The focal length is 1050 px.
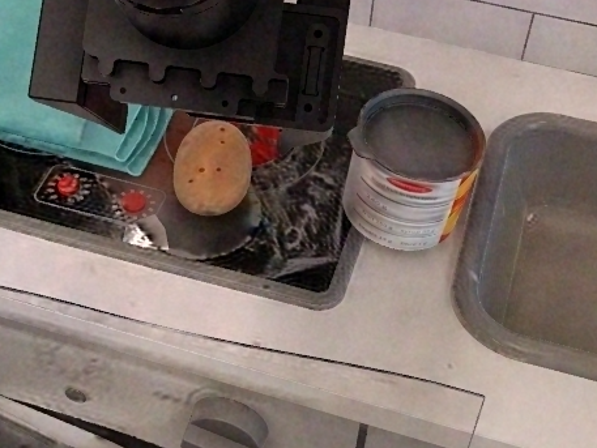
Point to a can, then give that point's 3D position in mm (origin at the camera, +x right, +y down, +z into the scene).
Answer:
(412, 212), at (56, -6, 523)

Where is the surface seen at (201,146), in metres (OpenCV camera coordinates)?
(-0.050, -0.040, 0.542)

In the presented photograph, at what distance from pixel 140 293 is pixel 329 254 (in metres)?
0.098

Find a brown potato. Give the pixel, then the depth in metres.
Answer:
(201, 163), 0.533 metres

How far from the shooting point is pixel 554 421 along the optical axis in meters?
0.483

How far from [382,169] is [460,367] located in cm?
10.2

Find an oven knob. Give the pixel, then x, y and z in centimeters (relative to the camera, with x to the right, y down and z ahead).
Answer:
(217,440), at (-4.1, 10.9, 53.1)

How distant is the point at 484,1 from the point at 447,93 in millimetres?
60

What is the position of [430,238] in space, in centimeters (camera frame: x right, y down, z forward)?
(6.8, 0.7, 54.3)

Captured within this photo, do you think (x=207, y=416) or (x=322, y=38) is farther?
(x=207, y=416)

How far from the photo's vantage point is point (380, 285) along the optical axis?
533mm

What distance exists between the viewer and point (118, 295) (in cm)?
52.0

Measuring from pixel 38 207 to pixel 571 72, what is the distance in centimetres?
33.6

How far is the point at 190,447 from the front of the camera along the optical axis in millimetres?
530

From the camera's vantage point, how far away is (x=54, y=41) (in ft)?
1.405

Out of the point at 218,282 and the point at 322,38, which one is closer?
the point at 322,38

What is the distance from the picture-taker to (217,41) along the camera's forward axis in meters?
0.400

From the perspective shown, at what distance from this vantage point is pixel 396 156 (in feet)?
1.718

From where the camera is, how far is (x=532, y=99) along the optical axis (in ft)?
2.091

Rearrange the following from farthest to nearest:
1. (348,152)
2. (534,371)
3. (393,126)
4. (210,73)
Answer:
(348,152) > (393,126) > (534,371) > (210,73)
